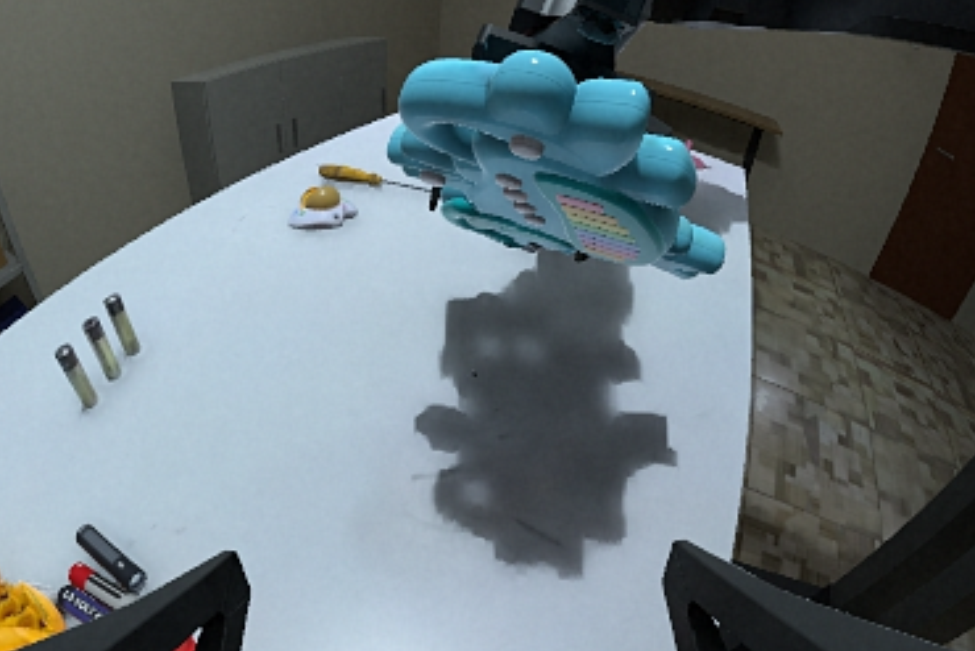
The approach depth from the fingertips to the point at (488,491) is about 14.4 cm.
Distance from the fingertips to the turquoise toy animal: 11.9 cm.
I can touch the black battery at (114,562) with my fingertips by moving 17.1 cm left, 8.2 cm down and 7.0 cm forward.
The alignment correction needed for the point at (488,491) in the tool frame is 1.8 cm right and 8.0 cm down.
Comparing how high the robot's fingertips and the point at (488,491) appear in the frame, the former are lower.
